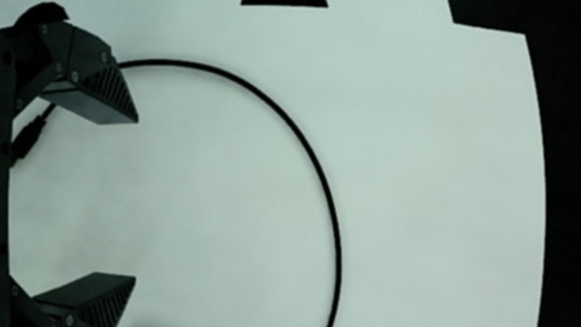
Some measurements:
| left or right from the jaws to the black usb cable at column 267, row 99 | right |
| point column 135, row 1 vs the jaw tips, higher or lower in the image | higher |
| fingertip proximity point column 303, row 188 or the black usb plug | black usb plug |
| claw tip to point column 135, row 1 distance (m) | 0.18 |
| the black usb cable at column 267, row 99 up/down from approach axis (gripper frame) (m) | up by 0.08 |
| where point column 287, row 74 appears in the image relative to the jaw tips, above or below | above |
